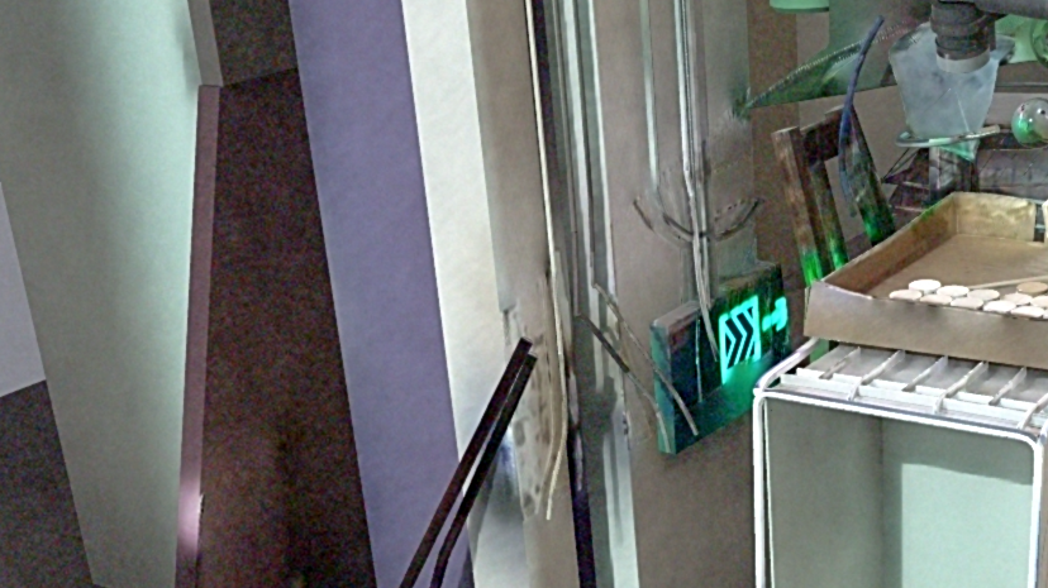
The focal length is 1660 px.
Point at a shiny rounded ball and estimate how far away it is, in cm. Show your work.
Pixel: (1038, 124)
Edges: (1036, 97), (1036, 149)
Span in the image = 149 - 97 = 52 px
Actual span ≈ 6.0 cm
Depth = focal length · actual span / span in the image = 1660 · 6.0 / 52 = 191.5 cm
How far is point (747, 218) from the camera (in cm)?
235.4
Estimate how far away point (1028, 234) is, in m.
2.111
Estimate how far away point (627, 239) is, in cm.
215.6
